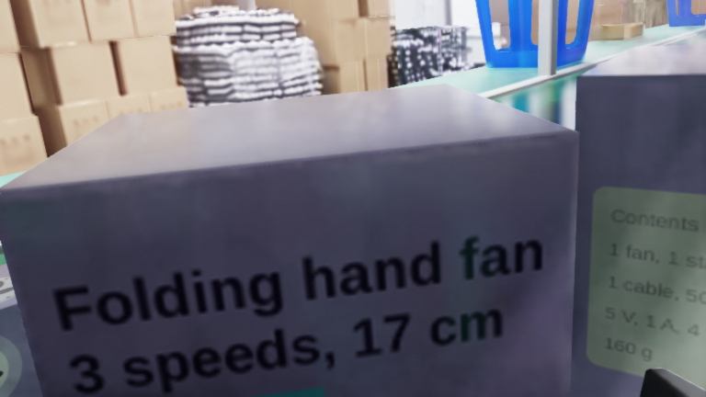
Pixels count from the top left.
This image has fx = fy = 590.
Report the distance the spot at <638, 192> lies ahead of the fingertips along the gripper's heading. No need to be exact. Tell me briefly. Answer: Looking down the gripper's axis, the fingertips are behind the spot at <638, 192> by 5cm.
By how much, and which way, is the spot at <589, 329> off to the side of the gripper? No need to be exact. Tell me briefly. Answer: The off-center distance of the spot at <589, 329> from the gripper centerline is 6cm right.
How far does the hand have to reach forward to get level with the spot at <589, 329>? No need to be exact. Tell me briefly. Answer: The remaining forward travel before the fingers are even with the spot at <589, 329> is 4cm.
How far is the spot at <194, 145> from the end effector fingertips? No need to be exact. Tell me briefly. Answer: The straight-line distance between the gripper tips and the spot at <194, 145> is 5cm.
Give the lateral move that would center the gripper on the spot at <638, 192>. No need to be exact. Tell me briefly. Answer: The lateral move that lines the hand up with the spot at <638, 192> is 7cm right.
